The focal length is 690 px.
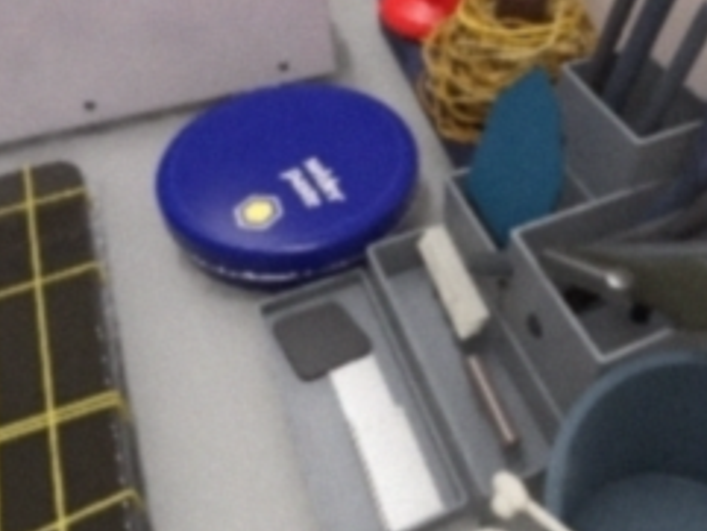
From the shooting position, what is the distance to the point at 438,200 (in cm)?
27.3

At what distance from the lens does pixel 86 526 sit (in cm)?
19.2

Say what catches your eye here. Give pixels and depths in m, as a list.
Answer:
- grey desk organizer (596, 218): 0.191 m
- black rectangular slab (19, 473): 0.202 m

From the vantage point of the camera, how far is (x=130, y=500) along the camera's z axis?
0.195 meters

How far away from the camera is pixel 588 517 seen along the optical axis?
0.621 ft

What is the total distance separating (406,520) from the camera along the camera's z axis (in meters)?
0.197

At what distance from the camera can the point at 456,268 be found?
0.222 m

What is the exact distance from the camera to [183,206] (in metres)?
0.248

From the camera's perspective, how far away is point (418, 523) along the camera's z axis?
0.191 m
